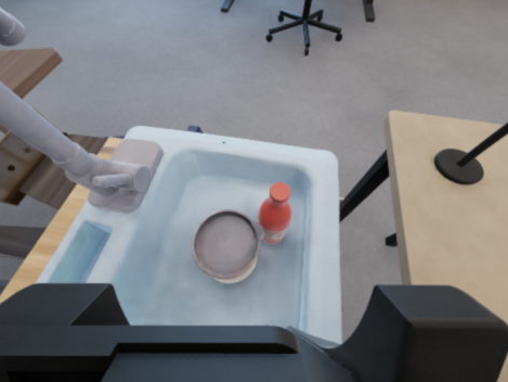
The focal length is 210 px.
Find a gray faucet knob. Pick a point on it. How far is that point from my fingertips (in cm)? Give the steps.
Where the fingertips would meet: pixel (246, 331), depth ≈ 13.6 cm
Gray faucet knob: pixel (98, 182), depth ≈ 14.9 cm
Ahead = object depth - fingertip depth = 14.9 - 13.6 = 1.3 cm
Right of the fingertips ≈ -10.5 cm
Down from the fingertips ≈ -9.6 cm
Straight-line distance = √(ahead² + right² + down²) = √(1.3² + (-10.5)² + (-9.6)²) = 14.3 cm
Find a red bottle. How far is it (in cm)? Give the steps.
Position in the image: (277, 219)
Edges: (258, 213), (292, 213)
Apparent span = 292 - 258 = 34 px
Actual span ≈ 3.2 cm
Depth = focal length · actual span / apparent span = 210 · 3.2 / 34 = 19.8 cm
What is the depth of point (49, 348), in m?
0.032
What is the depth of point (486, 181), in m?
0.353
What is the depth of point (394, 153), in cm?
38.7
